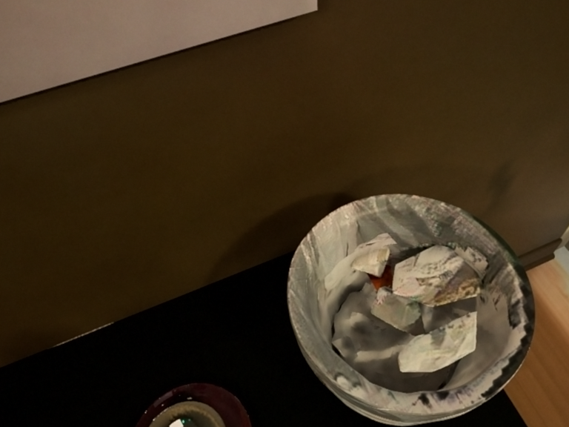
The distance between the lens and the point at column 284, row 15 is 47.5 cm.
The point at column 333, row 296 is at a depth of 69.7 cm.
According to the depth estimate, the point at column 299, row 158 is 72.1 cm from the camera.
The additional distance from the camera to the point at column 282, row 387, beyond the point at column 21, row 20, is 40.1 cm.
